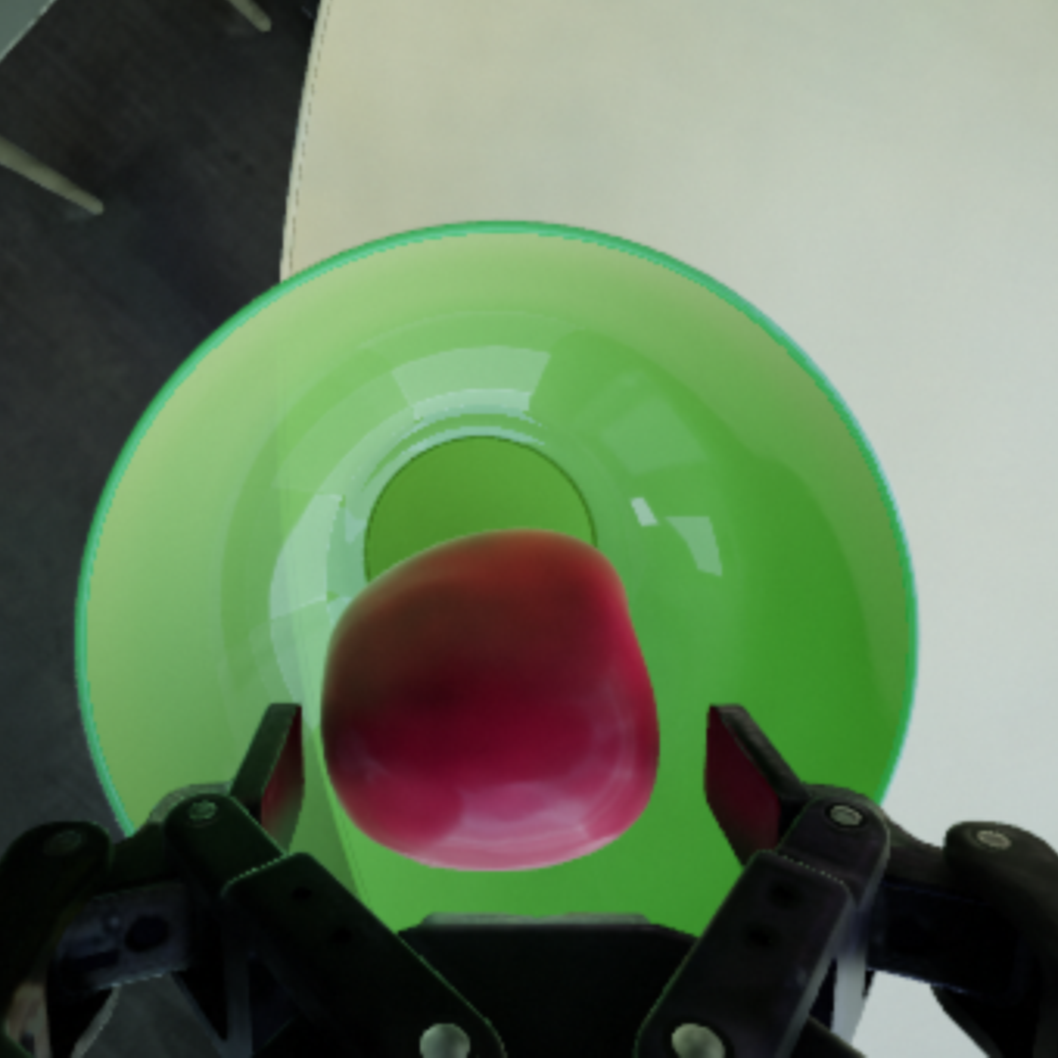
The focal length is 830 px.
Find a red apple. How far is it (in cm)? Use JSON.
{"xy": [437, 735], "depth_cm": 15.6}
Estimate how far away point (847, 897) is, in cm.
10.3
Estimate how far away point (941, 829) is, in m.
0.243
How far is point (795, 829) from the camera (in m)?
0.122
